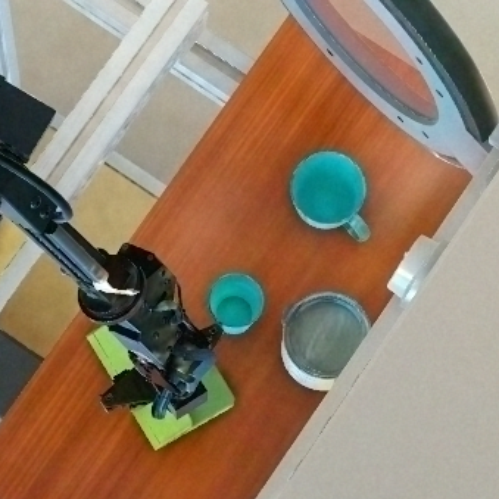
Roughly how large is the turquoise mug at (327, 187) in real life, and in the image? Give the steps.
Real span: about 5.9 cm
Endpoints: (325, 151), (330, 227)
Apparent span = sqrt((330 - 325)^2 + (227 - 151)^2) = 76 px
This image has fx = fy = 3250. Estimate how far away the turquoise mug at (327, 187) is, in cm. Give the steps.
Distance = focal length * real span / apparent span = 3250 * 5.9 / 76 = 252.3 cm
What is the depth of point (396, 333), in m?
1.939
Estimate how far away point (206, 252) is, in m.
2.444
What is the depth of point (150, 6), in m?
2.440
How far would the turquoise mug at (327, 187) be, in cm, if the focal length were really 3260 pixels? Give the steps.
Distance = focal length * real span / apparent span = 3260 * 5.9 / 76 = 253.1 cm
